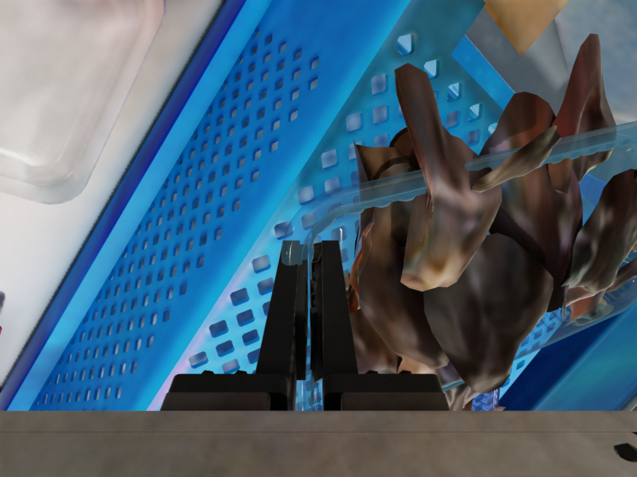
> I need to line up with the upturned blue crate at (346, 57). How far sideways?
Right: 0.7 inches.
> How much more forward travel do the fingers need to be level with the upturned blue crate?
~4.8 inches.
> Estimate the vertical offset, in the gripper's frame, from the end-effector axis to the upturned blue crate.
Up: 2.6 inches.
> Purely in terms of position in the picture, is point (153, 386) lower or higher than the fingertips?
Lower.
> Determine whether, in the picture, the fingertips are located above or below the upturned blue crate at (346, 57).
Below.
